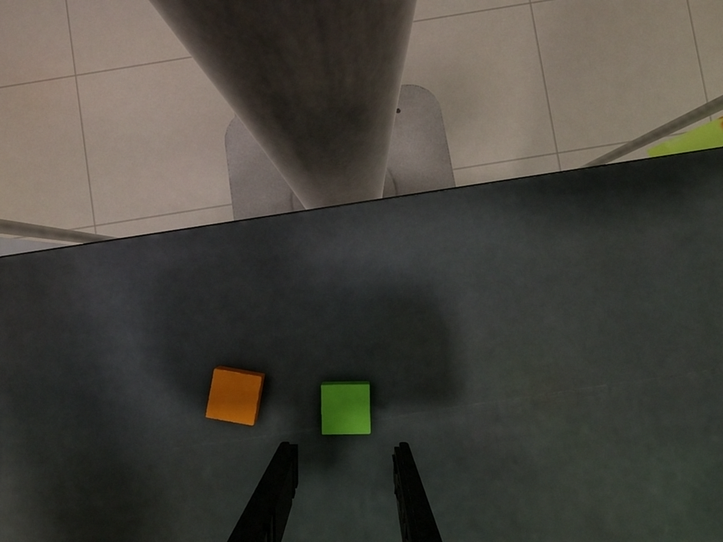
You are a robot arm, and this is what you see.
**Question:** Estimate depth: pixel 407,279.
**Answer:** 0.128m

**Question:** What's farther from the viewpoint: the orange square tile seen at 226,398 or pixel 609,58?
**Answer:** Pixel 609,58

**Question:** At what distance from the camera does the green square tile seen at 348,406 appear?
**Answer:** 0.122m

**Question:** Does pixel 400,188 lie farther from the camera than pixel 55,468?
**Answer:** Yes

